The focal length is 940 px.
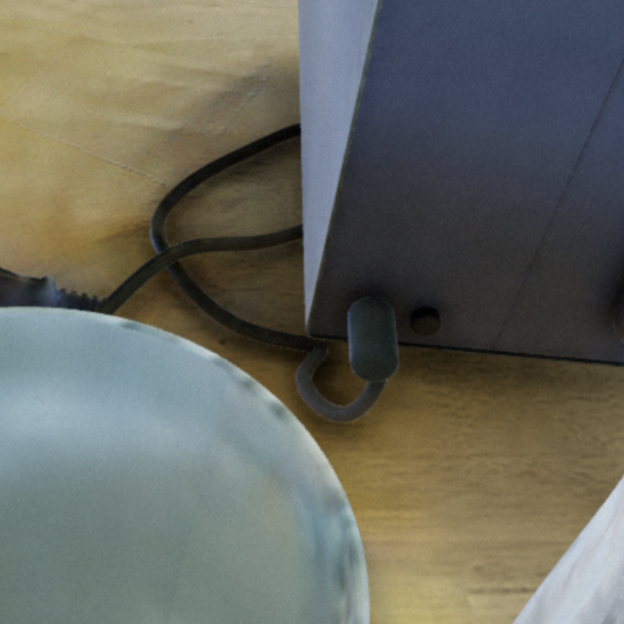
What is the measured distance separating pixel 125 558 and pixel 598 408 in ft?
0.78

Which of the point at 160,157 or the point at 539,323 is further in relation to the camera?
the point at 160,157

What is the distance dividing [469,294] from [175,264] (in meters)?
0.12

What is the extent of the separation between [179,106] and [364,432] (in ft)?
0.66

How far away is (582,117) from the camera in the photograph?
271mm

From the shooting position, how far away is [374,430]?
1.112 feet

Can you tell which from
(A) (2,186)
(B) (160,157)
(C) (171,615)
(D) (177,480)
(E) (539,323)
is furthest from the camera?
(B) (160,157)

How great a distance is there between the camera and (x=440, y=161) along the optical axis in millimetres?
282

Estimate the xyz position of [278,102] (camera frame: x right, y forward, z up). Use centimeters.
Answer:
(-1.6, 47.2, 10.3)

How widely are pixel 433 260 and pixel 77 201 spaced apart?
0.17m

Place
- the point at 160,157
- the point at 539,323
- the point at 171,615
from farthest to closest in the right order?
the point at 160,157, the point at 539,323, the point at 171,615

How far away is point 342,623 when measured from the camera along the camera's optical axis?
0.393ft

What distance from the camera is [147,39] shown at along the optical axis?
19.38 inches

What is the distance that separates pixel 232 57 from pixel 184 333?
0.636 ft

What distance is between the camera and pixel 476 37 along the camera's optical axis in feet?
0.83

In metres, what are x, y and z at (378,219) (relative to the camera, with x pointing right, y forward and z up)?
(0.021, 0.297, 0.029)

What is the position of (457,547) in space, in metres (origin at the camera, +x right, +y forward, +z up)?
(0.049, 0.310, -0.079)

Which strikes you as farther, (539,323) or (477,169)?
(539,323)

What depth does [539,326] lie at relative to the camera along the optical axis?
0.33 meters

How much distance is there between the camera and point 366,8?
262 millimetres

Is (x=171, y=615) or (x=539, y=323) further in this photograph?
(x=539, y=323)

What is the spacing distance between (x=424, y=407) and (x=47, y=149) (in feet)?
0.67

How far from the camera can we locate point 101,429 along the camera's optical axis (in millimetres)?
157
